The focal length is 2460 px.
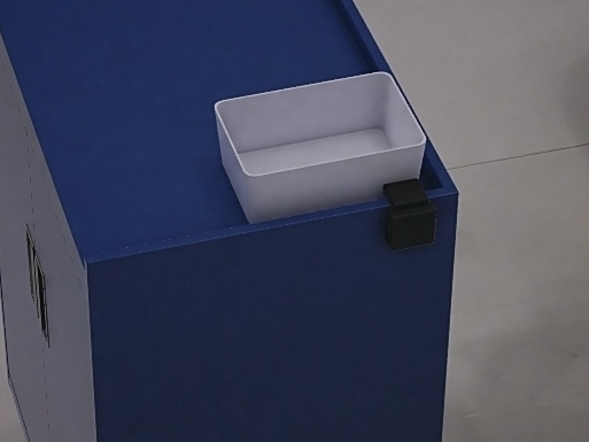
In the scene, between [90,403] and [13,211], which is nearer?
[90,403]

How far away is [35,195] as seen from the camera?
9.195 feet

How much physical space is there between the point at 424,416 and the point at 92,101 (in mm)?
516

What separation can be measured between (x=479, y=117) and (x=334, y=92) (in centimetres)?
143.7

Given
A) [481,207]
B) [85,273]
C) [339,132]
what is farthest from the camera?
[481,207]

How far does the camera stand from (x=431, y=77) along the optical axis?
163.61 inches

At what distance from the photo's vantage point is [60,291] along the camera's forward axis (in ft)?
8.983

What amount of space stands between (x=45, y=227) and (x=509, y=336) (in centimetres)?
109.2

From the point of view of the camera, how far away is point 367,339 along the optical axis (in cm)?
268.6

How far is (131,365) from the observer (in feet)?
8.545

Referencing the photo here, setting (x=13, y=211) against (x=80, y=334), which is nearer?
(x=80, y=334)

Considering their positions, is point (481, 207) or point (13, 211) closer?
point (13, 211)

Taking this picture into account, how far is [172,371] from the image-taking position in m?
2.628

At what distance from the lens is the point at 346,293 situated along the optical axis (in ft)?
8.636

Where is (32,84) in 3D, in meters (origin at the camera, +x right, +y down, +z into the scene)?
(-0.294, -0.153, 2.762)

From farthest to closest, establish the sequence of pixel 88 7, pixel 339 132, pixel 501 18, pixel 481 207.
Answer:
pixel 501 18, pixel 481 207, pixel 88 7, pixel 339 132

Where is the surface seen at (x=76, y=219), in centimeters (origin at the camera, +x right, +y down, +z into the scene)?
(-22.9, -0.1, 258.2)

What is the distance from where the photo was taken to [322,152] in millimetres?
2670

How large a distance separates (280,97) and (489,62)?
159.3 cm

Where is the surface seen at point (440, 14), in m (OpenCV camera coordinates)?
(0.255, -0.361, 4.297)

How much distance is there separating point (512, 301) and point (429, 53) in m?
0.642

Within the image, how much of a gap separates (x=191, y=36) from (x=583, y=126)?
1.359 m

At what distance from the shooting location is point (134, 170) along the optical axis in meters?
2.646
